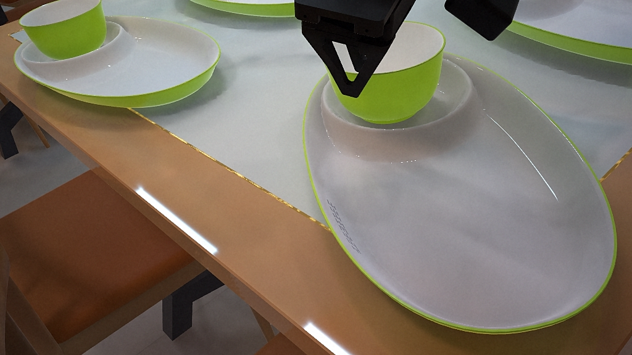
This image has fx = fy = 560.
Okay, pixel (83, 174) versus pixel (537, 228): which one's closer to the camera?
Pixel (537, 228)
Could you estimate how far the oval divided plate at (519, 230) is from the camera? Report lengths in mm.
~389 mm
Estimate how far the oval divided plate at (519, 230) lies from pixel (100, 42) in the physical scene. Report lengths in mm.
~644 mm
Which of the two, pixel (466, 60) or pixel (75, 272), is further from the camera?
Pixel (75, 272)
